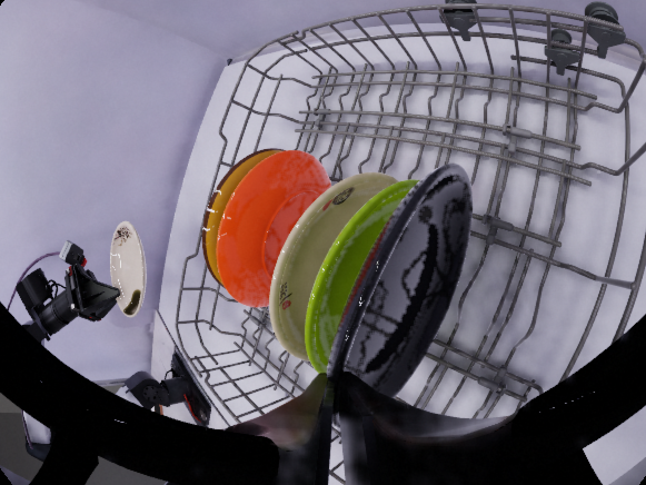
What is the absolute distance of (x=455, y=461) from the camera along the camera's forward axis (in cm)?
1.5

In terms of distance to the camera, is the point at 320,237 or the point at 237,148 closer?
the point at 320,237

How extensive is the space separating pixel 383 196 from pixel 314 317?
7.2 centimetres

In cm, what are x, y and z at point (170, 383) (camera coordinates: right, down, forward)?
(-34.4, 31.9, 50.1)

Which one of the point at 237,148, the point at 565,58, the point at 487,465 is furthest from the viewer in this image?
the point at 237,148

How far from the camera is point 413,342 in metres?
0.186

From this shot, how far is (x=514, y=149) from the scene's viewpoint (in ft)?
0.610

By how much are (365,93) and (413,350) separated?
27.6 centimetres

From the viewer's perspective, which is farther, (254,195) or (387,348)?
(254,195)

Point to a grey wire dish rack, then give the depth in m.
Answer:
(454,13), 0.148 m

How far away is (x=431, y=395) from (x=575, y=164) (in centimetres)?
24.1

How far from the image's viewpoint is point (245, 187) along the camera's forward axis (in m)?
0.191

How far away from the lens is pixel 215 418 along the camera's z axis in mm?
474

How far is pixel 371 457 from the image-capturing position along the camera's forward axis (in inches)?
1.53

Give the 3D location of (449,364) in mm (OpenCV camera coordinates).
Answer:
(112, 109, 211)

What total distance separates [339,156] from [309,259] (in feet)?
0.548

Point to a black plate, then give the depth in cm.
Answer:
[389,324], 14.9 cm

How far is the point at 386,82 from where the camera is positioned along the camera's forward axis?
271 mm

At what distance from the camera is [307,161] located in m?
0.232

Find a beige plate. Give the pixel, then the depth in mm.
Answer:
(127, 246), 380 mm
